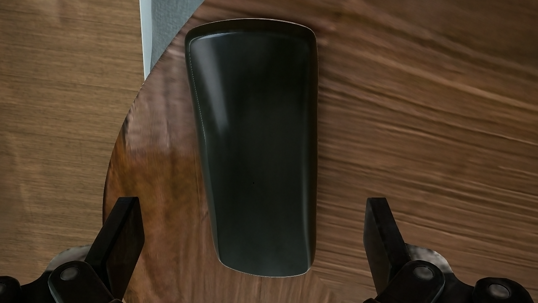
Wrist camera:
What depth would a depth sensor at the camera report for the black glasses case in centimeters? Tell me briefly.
It's roughly 19.8 cm from the lens.
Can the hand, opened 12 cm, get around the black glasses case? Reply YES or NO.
YES
